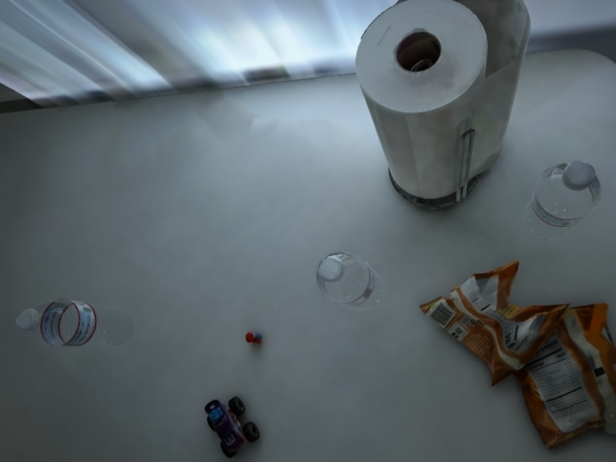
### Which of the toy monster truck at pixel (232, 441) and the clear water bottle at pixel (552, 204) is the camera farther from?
the toy monster truck

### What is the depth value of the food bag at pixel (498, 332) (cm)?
59.7 centimeters

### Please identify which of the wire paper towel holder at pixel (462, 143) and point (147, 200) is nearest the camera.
the wire paper towel holder at pixel (462, 143)

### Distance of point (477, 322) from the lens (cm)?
61.9 centimeters

